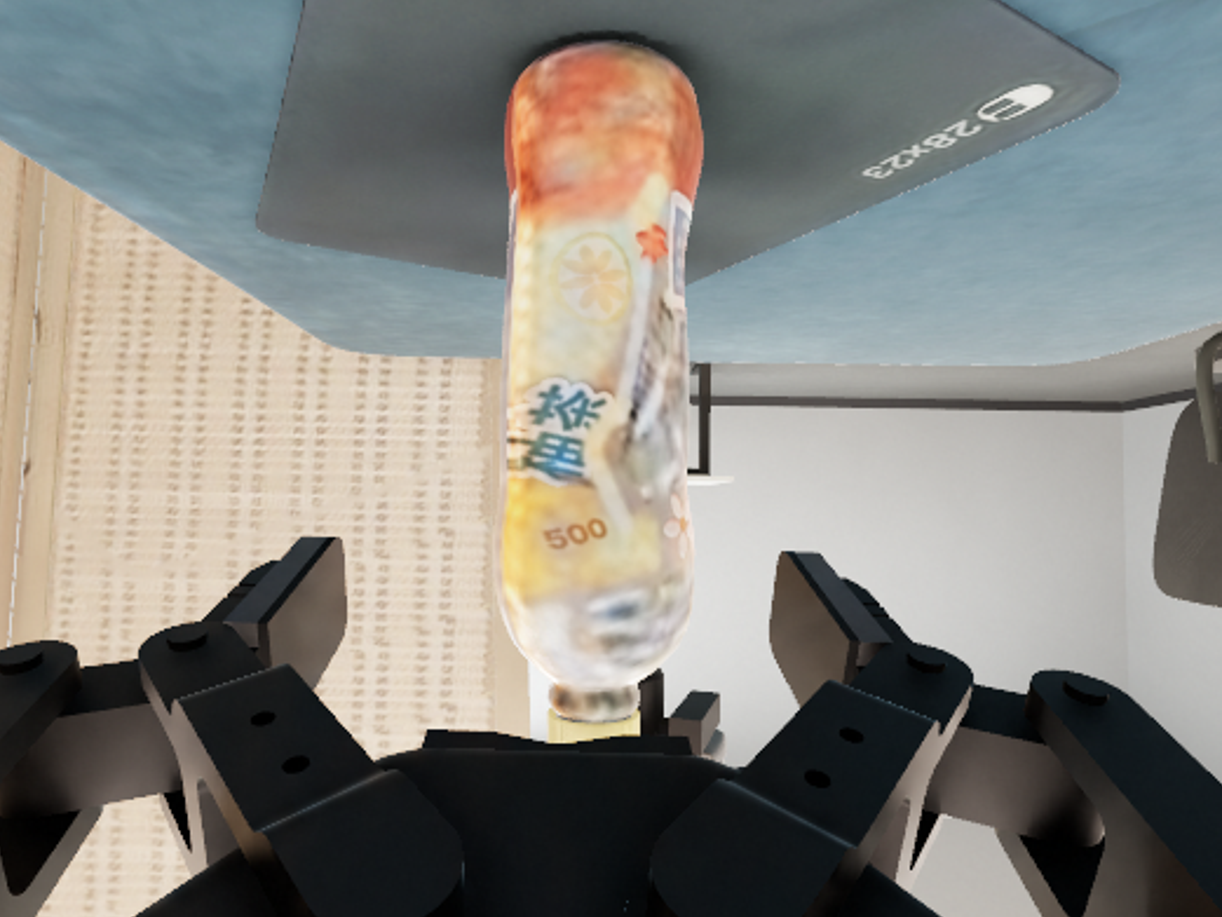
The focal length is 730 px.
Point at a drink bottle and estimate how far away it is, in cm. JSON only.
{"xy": [557, 526], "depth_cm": 20.8}
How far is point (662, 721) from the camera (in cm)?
60.4
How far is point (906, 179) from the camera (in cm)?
30.9
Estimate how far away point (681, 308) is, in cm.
22.8
